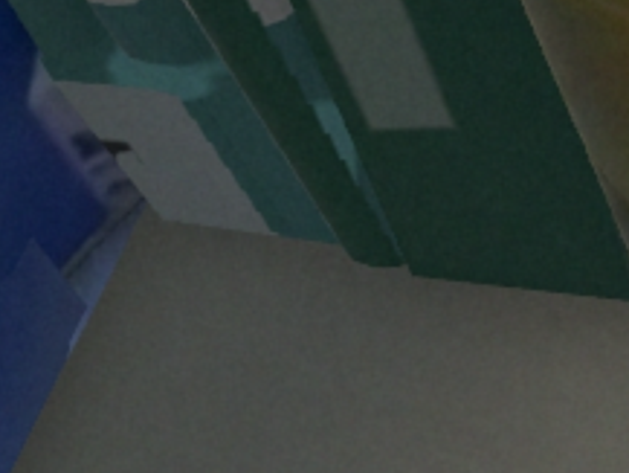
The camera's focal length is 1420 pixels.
[request] Estimate how far the point at (7, 343) lies from the point at (111, 56) in the physical scene.
[reply] approximately 5.2 centimeters
[request] Farther one, the point at (111, 56) or the point at (242, 44)?
[reply] the point at (111, 56)
[request] Give me the depth of the point at (102, 91).
[reply] approximately 23.1 centimeters
[request] For this image, is the point at (100, 195) less than 57 centimeters away from the camera? Return a boolean.
[reply] true
